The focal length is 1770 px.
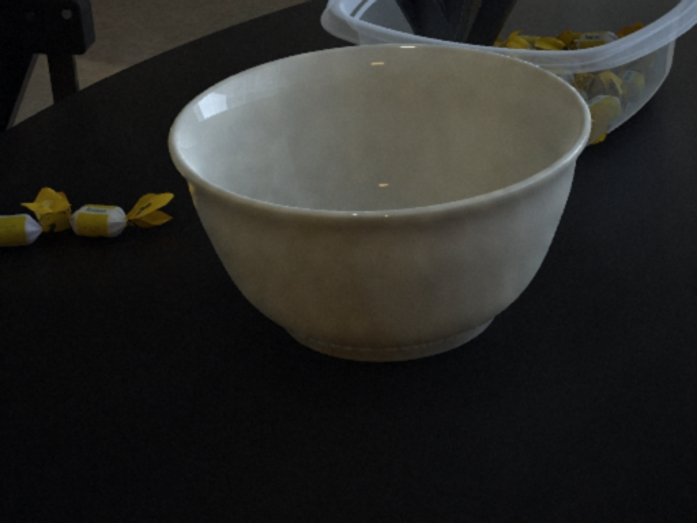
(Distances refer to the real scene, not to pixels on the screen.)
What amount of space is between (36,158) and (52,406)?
0.760 feet

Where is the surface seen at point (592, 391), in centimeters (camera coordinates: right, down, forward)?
(9.1, 4.8, 65.8)

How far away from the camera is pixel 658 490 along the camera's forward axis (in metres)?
0.601

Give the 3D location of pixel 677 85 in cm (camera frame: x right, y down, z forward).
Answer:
(16.8, -9.0, 90.7)

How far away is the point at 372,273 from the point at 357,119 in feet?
0.465

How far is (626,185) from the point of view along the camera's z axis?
808 millimetres

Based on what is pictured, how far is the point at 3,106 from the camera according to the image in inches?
43.20

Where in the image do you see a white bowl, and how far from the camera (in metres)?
(335, 183), 0.760 metres

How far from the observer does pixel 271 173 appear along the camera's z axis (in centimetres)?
74.5

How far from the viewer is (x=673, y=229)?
0.768 metres

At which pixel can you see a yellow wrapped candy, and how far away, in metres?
(15, 234), 0.782 metres

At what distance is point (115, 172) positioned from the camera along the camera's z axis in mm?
853

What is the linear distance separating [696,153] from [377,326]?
24.8cm

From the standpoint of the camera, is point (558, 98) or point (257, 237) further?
point (558, 98)

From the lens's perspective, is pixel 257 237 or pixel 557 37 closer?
pixel 257 237

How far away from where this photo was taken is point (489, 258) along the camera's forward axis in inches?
25.27

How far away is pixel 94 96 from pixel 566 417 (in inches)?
15.44

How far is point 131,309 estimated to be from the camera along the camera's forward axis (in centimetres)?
73.2

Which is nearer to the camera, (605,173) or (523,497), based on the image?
(523,497)
